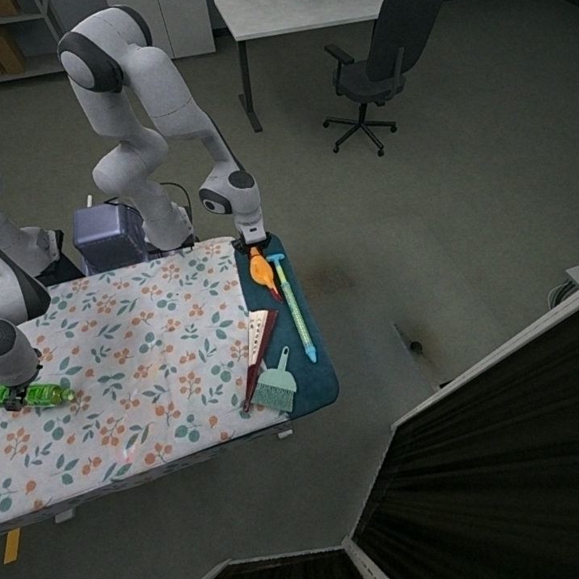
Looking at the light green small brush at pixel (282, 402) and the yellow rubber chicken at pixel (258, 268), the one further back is the yellow rubber chicken.
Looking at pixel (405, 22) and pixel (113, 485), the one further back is pixel (405, 22).
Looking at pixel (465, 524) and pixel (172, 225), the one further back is pixel (172, 225).
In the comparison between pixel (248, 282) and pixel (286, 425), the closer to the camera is pixel (286, 425).
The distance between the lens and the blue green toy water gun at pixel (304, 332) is one hundred four centimetres.
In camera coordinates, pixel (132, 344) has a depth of one hundred six centimetres.
